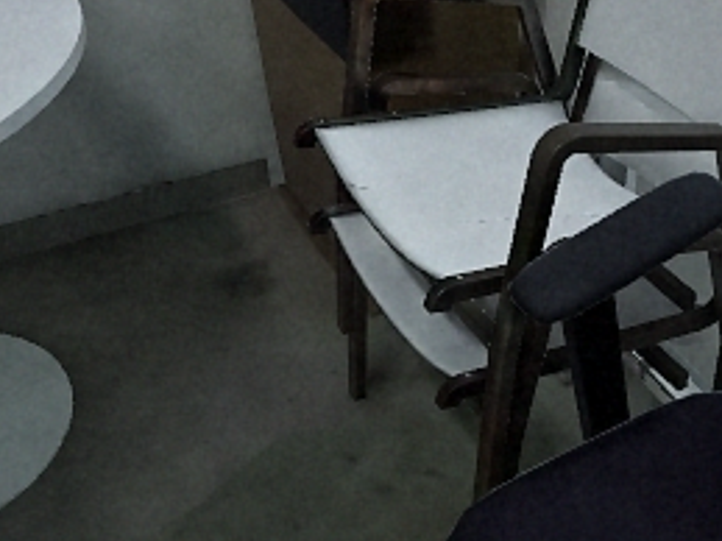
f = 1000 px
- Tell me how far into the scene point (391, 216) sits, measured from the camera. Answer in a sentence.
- It's about 1.39 meters away.
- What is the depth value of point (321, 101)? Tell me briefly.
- Maybe 1.94 meters.
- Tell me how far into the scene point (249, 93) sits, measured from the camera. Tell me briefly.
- Roughly 2.32 meters from the viewpoint.
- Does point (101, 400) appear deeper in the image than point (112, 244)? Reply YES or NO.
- NO.
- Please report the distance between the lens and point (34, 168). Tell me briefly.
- Roughly 2.22 meters from the viewpoint.
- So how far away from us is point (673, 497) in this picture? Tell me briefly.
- About 1.03 meters from the camera.
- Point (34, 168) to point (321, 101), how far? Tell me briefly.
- Roughly 0.68 meters.
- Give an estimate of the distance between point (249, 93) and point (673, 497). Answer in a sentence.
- I get 1.55 meters.
